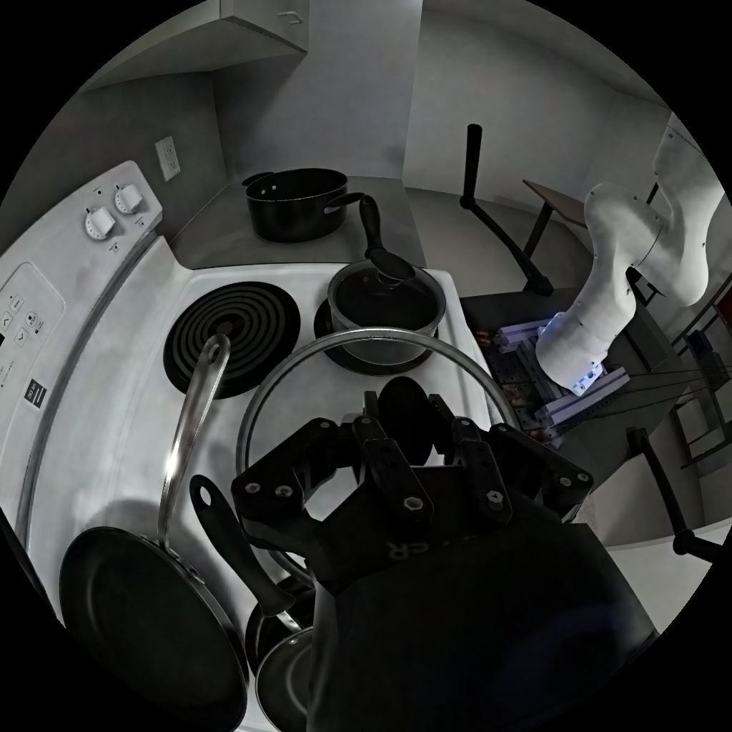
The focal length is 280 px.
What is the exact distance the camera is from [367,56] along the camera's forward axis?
427 millimetres

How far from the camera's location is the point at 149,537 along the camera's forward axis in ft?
0.61

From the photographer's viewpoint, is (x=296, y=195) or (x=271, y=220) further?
(x=296, y=195)

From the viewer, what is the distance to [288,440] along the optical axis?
0.331ft

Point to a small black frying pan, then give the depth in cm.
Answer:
(227, 535), 17.3 cm

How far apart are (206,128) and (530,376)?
1164mm

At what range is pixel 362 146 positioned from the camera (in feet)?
2.30

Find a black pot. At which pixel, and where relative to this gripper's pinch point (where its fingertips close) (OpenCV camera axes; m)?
(317, 211), offset (-0.115, -0.320, 0.292)

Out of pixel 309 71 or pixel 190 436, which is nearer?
pixel 190 436

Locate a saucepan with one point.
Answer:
(373, 229)

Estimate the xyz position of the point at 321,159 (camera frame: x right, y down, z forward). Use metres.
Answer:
(-0.150, -0.694, 0.736)

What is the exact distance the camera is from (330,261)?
48.9 centimetres

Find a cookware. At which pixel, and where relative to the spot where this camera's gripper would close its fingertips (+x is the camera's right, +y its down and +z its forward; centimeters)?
(399,282), offset (1.7, -12.3, 13.8)

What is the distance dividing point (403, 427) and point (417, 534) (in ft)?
0.29

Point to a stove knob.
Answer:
[102,226]

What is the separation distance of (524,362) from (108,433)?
31.96 inches

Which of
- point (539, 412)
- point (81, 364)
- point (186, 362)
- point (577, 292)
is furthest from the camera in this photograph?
point (577, 292)

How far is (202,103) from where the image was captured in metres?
0.45

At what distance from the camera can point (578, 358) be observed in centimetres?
42.0

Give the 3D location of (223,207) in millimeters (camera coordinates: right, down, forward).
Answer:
(-424, -470, 647)

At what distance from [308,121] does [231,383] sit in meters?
0.83

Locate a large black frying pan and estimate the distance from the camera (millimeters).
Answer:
(195, 623), 158 millimeters

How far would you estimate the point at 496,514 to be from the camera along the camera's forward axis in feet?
0.21
